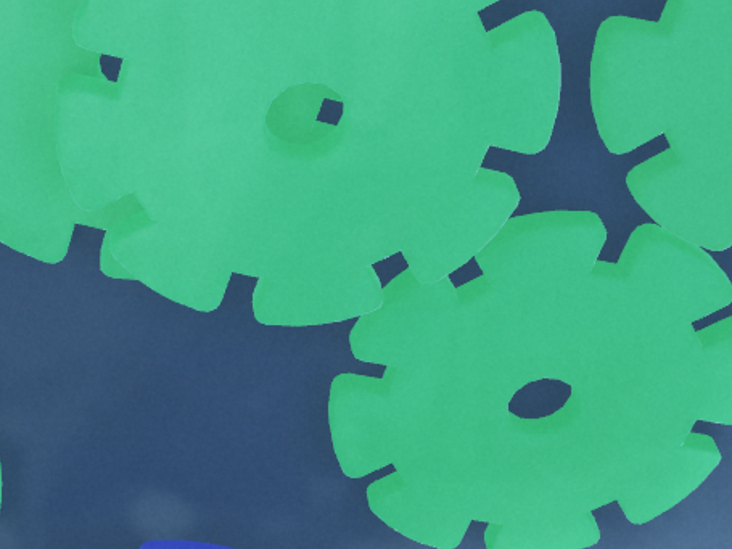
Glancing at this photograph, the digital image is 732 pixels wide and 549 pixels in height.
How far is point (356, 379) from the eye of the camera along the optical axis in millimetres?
113

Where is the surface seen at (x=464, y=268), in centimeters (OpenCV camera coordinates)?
(0.7, 0.0, 11.0)

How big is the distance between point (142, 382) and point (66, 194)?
0.063 feet

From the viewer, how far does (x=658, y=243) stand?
0.355 ft

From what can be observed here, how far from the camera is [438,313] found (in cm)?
10.9

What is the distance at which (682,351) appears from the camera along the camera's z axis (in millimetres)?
114

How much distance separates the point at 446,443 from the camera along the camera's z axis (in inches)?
4.56

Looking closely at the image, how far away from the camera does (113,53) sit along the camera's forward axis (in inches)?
3.59

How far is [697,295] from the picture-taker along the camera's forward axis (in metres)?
0.111

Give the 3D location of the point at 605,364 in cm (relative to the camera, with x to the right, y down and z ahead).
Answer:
(1.8, 0.7, 11.4)

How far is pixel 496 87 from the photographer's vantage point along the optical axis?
0.318 feet

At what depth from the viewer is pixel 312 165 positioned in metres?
0.098

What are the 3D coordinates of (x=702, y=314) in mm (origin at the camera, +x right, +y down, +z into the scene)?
(25, 3, 112)
